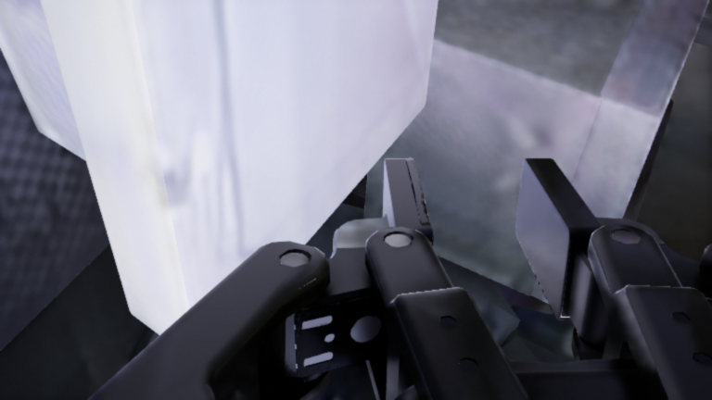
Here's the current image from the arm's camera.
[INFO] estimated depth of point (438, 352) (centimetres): 9.0
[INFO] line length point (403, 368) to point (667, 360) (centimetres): 3.5
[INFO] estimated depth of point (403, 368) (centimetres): 10.2
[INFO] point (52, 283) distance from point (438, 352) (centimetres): 67.3
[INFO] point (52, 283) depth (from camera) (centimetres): 68.5
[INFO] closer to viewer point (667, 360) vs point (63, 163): point (667, 360)
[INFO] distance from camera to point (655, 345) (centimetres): 9.2
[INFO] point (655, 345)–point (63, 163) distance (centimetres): 63.0
